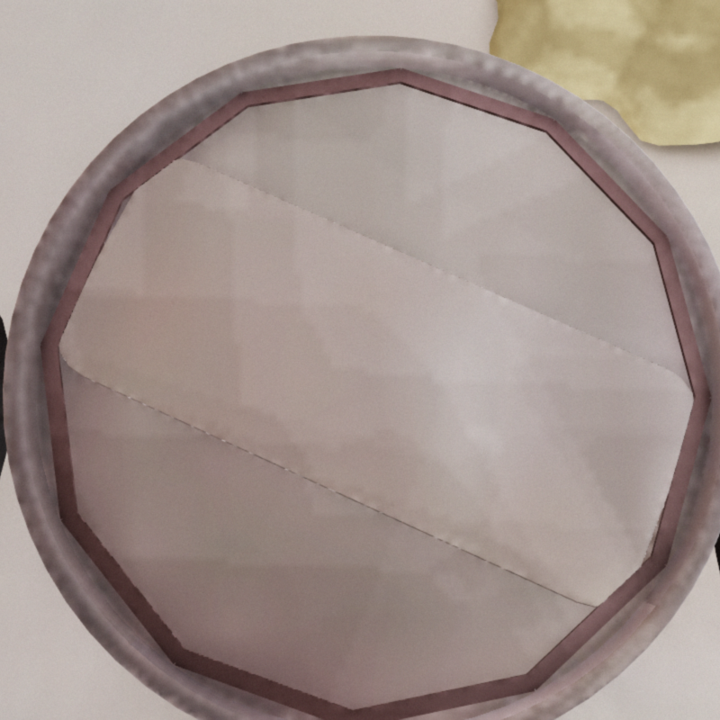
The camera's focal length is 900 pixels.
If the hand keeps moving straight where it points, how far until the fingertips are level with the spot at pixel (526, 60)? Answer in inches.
4.8
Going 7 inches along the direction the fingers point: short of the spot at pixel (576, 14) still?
No
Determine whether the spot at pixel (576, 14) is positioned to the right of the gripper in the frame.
Yes
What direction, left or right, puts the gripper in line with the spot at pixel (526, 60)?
right
